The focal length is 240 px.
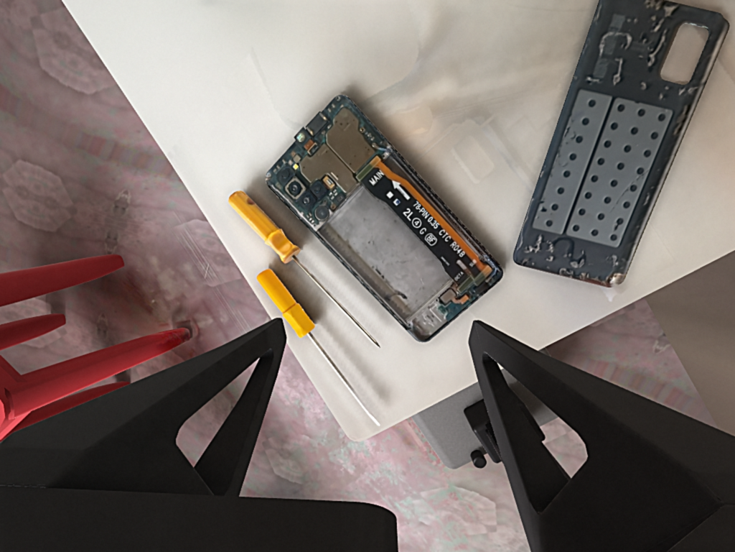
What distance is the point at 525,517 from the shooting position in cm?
7.5

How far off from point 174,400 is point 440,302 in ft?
0.457

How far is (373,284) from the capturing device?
0.161 metres

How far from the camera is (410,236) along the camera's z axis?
0.510 feet

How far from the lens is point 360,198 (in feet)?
0.504

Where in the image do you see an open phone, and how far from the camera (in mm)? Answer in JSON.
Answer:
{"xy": [382, 204], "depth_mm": 153}

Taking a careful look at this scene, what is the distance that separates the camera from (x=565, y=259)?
0.154m

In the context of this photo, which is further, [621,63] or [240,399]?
[621,63]

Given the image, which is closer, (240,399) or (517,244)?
(240,399)

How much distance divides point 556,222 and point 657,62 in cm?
10.1

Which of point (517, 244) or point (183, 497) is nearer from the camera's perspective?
point (183, 497)

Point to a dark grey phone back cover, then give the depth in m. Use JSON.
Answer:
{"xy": [643, 117], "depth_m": 0.141}

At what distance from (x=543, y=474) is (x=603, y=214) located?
0.156 m

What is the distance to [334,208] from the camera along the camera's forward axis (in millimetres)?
152

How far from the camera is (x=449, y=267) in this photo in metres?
0.150

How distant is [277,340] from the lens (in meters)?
0.108

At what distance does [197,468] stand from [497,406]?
108mm

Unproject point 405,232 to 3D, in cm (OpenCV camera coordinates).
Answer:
(2.5, -2.8, 15.5)

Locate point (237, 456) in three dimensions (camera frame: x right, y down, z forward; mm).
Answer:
(-45, 62, 82)

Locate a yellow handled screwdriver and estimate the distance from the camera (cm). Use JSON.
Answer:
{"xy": [286, 246], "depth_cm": 15.1}
